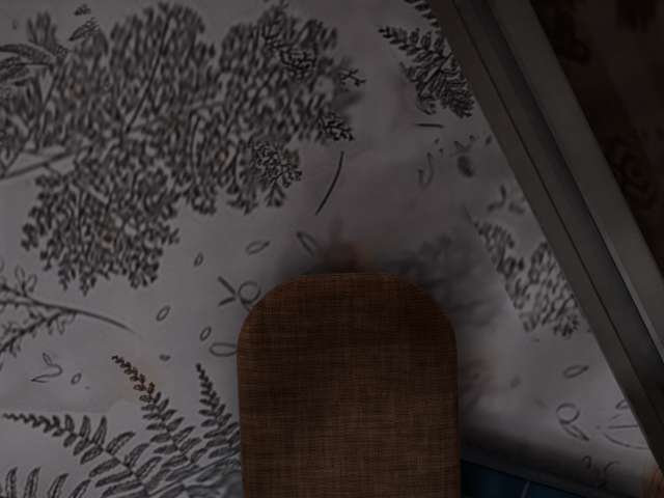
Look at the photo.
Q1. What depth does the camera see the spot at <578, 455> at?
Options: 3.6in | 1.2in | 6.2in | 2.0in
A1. 6.2in

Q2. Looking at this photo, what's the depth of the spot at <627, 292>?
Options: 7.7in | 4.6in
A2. 7.7in

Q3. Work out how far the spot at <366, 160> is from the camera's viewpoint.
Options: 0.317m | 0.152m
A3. 0.152m

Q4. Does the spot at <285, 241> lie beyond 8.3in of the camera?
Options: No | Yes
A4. No

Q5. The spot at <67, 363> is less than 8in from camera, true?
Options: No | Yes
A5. Yes

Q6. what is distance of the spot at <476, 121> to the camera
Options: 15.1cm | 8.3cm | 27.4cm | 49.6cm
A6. 15.1cm

